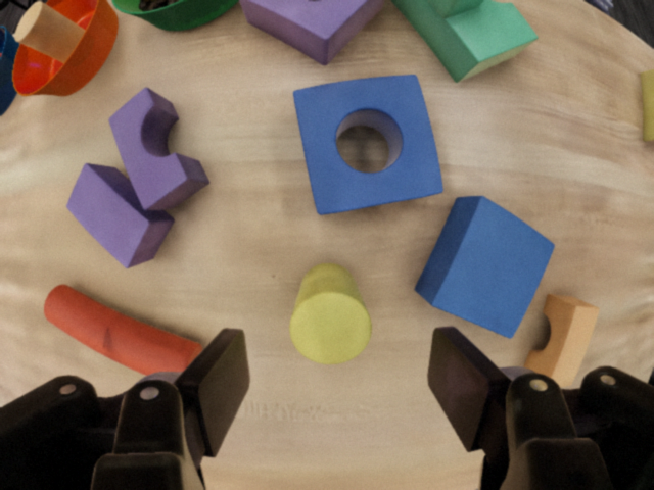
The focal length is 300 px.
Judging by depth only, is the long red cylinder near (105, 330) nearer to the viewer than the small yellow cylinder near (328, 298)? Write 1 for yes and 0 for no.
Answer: 0
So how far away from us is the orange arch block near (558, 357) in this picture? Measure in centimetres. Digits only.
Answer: 18
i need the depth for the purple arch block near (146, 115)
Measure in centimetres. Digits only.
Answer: 15
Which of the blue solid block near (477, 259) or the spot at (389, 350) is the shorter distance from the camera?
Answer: blue solid block near (477, 259)
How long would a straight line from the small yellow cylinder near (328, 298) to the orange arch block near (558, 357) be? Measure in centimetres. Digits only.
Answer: 20
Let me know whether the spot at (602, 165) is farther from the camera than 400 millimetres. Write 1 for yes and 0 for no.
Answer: 0
